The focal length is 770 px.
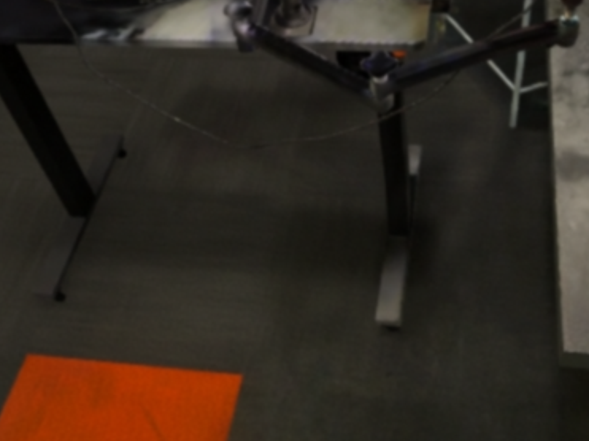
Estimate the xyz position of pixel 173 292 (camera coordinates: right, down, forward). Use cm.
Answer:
(-34.1, 20.2, 222.1)

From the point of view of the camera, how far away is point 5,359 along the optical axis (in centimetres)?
216.4

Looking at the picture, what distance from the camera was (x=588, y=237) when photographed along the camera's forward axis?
0.994m

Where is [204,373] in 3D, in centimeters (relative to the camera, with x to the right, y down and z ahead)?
(-23.5, 39.7, 205.2)

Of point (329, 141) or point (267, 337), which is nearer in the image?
point (267, 337)

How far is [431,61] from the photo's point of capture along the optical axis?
85.0 centimetres

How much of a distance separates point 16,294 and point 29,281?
0.050m

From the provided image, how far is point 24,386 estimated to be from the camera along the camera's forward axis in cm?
210.4

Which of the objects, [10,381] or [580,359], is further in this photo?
[10,381]

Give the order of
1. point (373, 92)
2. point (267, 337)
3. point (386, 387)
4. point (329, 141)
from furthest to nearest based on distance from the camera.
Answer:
point (329, 141)
point (267, 337)
point (386, 387)
point (373, 92)

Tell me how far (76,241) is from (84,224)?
6.5cm

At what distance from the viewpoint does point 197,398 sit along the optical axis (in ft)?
6.598

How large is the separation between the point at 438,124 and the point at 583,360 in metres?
1.638

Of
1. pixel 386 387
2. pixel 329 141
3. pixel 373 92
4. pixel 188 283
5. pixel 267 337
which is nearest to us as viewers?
pixel 373 92

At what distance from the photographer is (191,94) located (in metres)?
2.723

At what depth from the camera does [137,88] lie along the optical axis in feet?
9.129

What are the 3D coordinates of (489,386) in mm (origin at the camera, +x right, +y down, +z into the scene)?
(482, 407, 1921)

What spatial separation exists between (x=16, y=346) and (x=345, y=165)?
108.6 centimetres

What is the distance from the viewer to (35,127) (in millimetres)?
2022

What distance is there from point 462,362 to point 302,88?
1147 millimetres

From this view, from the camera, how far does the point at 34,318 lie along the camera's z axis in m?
2.234

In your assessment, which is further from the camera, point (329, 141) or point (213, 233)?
point (329, 141)

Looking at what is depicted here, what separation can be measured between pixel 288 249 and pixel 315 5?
103.5 centimetres
